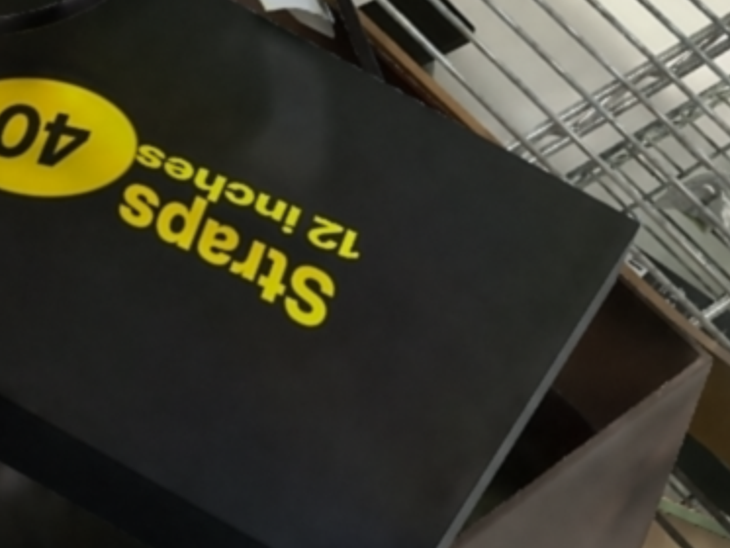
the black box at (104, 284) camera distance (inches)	23.3
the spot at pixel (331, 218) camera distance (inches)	24.4
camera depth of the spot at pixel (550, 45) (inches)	77.3
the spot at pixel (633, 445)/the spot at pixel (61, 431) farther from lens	spot at pixel (633, 445)
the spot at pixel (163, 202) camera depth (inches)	24.1
